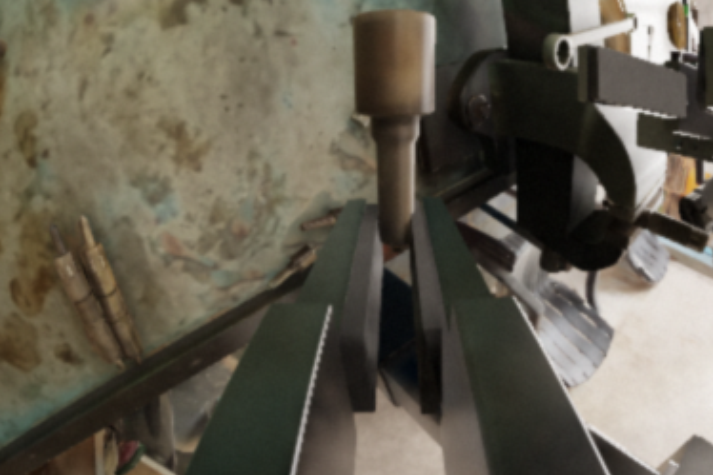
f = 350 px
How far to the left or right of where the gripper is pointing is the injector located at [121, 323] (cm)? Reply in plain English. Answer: 18.6 cm left to line up with the injector located at [121, 323].
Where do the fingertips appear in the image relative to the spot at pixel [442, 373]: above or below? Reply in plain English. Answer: The fingertips appear above the spot at pixel [442, 373] in the image.
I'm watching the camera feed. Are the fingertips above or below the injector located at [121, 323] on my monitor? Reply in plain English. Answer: The fingertips appear above the injector located at [121, 323] in the camera image.
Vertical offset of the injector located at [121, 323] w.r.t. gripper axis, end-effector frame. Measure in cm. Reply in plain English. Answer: I'd say 9.3 cm down.
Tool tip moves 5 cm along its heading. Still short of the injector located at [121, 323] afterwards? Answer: yes
